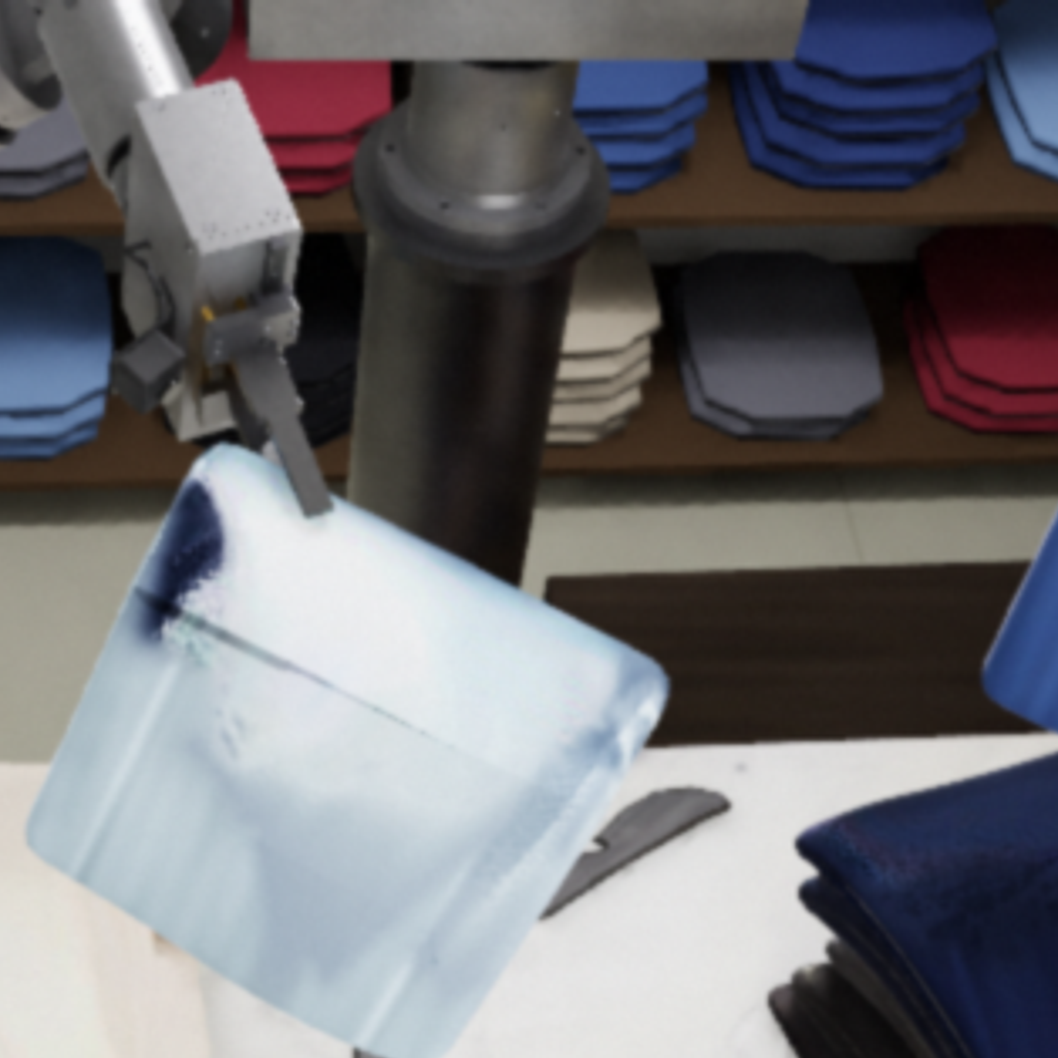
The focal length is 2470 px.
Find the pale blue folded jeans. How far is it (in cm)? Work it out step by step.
Pixel: (355, 874)
Endpoints: (104, 646), (558, 883)
Size in the image = sqrt((558 - 104)^2 + (883 - 646)^2) = 512 px
True size ≈ 19.7 cm
Distance = focal length * true size / size in the image = 2470 * 19.7 / 512 = 95.0 cm
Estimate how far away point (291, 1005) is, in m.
0.98
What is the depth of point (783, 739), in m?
2.84
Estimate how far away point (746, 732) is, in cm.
283.7
